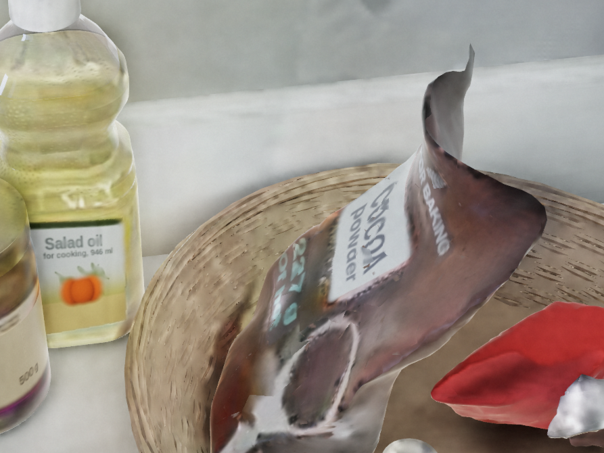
What distance is the red container @ <533, 348> from the camera at? Give it in cm. No need to be exact.
Answer: 70
What depth does the camera see pixel <271, 101> at? Give it in cm. No need to be exact.
Answer: 79
In this image, which is closer: pixel <316, 168> or the brown cocoa pouch @ <317, 330>?
Answer: brown cocoa pouch @ <317, 330>
Give an estimate of the distance between the red container @ <533, 348> and the crumpled white wrapper @ <594, 408>. Give it in cm. No need to be exact.
Answer: 5
What's the 3D distance the brown cocoa pouch @ <317, 330> to pixel <271, 101>? Give it in cm. No need to be exact.
Answer: 16
distance from camera to the crumpled white wrapper @ <594, 408>? Give it in cm. No need to be exact.
Answer: 67
does pixel <377, 228> sit closer to the lens than pixel <492, 83> does
Answer: yep
